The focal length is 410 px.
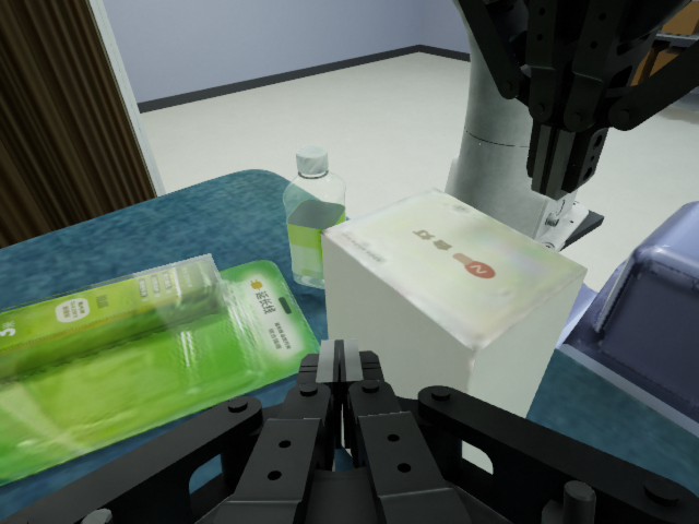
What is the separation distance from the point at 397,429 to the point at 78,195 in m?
1.303

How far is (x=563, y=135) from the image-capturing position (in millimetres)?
181

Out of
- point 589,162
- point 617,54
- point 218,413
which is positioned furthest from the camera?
point 589,162

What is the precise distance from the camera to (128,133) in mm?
1132

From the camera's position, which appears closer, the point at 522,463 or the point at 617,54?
the point at 522,463

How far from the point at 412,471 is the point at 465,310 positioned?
103mm

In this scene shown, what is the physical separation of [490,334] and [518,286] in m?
0.034

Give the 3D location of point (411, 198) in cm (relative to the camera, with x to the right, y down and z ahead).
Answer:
(3.7, -3.8, 24.2)

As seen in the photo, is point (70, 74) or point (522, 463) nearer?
point (522, 463)

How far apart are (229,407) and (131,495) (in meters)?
0.029

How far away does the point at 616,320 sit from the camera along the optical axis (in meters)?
0.550

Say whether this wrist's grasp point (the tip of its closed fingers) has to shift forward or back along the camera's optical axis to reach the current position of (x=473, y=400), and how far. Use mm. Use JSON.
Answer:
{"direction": "back", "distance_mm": 46}

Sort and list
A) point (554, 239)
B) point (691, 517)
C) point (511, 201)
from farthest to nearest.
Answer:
1. point (554, 239)
2. point (511, 201)
3. point (691, 517)

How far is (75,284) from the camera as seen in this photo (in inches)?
19.81

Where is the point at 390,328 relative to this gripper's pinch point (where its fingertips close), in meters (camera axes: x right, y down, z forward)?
(0.023, -0.009, 0.045)

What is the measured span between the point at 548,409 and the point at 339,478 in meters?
0.339

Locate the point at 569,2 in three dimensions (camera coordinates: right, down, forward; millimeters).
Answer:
(83, -97, 154)

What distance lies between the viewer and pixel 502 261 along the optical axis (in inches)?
7.60

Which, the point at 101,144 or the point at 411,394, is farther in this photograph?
the point at 101,144

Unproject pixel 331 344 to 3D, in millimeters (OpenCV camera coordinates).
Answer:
(-7, 30, 149)

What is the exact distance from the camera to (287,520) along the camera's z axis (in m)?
0.060

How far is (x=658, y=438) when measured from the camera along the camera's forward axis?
335mm

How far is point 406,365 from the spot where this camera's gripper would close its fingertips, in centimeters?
5.7

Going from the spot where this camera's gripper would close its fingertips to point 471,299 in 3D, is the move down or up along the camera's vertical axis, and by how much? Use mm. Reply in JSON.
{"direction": "up", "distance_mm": 25}

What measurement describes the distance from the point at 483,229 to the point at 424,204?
0.038 meters

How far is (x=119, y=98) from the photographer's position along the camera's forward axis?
3.542 feet

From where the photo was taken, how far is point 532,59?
0.170 m
